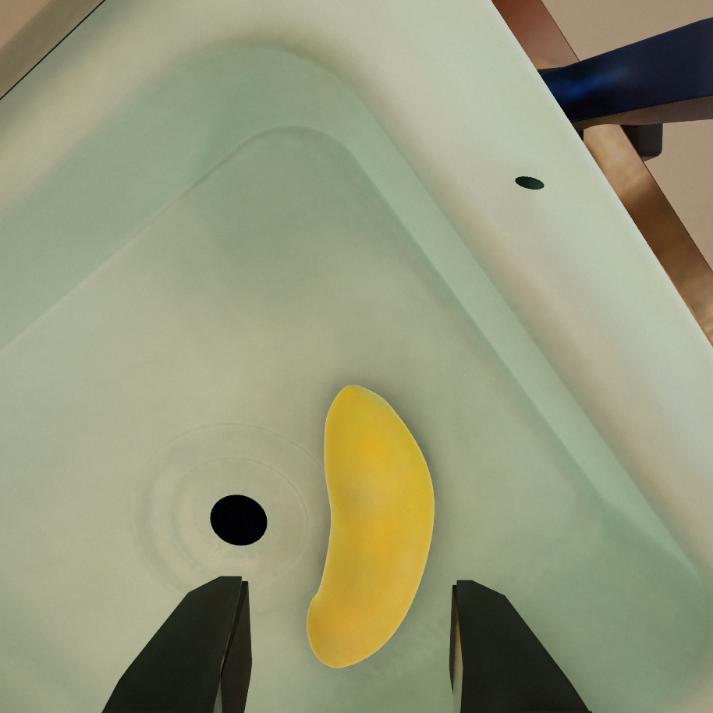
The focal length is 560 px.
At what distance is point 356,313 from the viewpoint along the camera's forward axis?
15.8cm

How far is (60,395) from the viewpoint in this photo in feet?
0.54

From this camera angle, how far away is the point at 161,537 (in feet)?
0.57

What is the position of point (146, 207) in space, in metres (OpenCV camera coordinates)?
(-0.054, -0.038, 0.143)

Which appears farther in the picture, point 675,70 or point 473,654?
point 675,70

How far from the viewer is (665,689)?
0.405 ft

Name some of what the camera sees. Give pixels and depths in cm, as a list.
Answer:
- yellow toy banana (391, 492): 13.7 cm

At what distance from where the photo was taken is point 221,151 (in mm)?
144

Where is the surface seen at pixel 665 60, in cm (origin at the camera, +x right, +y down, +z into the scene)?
(7.3, -7.0, 13.2)

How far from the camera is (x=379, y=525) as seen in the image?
0.14 meters

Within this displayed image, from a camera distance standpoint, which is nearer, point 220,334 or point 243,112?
point 243,112

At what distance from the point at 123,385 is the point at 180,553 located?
5.7 centimetres

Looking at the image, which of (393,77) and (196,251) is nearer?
(393,77)

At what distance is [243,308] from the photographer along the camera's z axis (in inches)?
6.26

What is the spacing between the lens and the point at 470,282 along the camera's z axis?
0.12 m

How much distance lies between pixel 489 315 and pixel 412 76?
0.06 m

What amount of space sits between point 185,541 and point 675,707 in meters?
0.14
